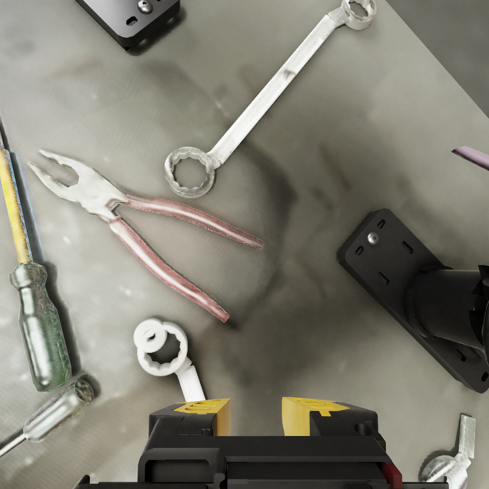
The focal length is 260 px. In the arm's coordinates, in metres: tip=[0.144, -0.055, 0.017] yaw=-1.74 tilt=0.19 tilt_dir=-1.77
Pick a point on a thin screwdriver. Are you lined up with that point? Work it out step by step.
Thin screwdriver: at (48, 420)
Going straight down, the gripper lands at: (236, 360)
Gap right in the picture ≈ -0.138 m
Gap up in the picture ≈ -0.025 m
Picture right, in the arm's axes = (cos(yaw), sin(yaw)) = (cos(-1.74), sin(-1.74)) = (-0.168, -0.986)
Picture up, in the arm's axes = (-sin(yaw), cos(yaw)) = (0.986, -0.168)
Move = gap right × picture right + gap up × picture up = -0.138 × (-0.168, -0.986) + (-0.025) × (0.986, -0.168) = (-0.001, 0.140) m
Target = tip + move = (0.144, -0.055) + (-0.001, 0.140) = (0.143, 0.085) m
Length of the move = √((-0.001)² + 0.140²) = 0.140 m
Lined up (within 0.02 m)? 0.140 ≥ 0.02, so no
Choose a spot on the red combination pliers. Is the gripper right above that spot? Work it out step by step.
Red combination pliers: at (102, 202)
Going straight down, the gripper lands at: (236, 360)
Gap right in the picture ≈ -0.114 m
Gap up in the picture ≈ 0.137 m
Picture right, in the arm's axes = (cos(yaw), sin(yaw)) = (cos(-1.74), sin(-1.74)) = (-0.168, -0.986)
Picture up, in the arm's axes = (-sin(yaw), cos(yaw)) = (0.986, -0.168)
Move = gap right × picture right + gap up × picture up = -0.114 × (-0.168, -0.986) + 0.137 × (0.986, -0.168) = (0.154, 0.089) m
Target = tip + move = (0.144, -0.055) + (0.154, 0.089) = (0.298, 0.034) m
Length of the move = √(0.154² + 0.089²) = 0.178 m
Lined up (within 0.02 m)? 0.178 ≥ 0.02, so no
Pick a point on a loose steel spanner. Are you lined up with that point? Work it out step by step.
Loose steel spanner: at (252, 116)
Going straight down, the gripper lands at: (236, 360)
Gap right in the picture ≈ 0.014 m
Gap up in the picture ≈ 0.228 m
Picture right, in the arm's axes = (cos(yaw), sin(yaw)) = (cos(-1.74), sin(-1.74)) = (-0.168, -0.986)
Picture up, in the arm's axes = (-sin(yaw), cos(yaw)) = (0.986, -0.168)
Move = gap right × picture right + gap up × picture up = 0.014 × (-0.168, -0.986) + 0.228 × (0.986, -0.168) = (0.222, -0.052) m
Target = tip + move = (0.144, -0.055) + (0.222, -0.052) = (0.366, -0.107) m
Length of the move = √(0.222² + (-0.052)²) = 0.228 m
Lined up (within 0.02 m)? 0.228 ≥ 0.02, so no
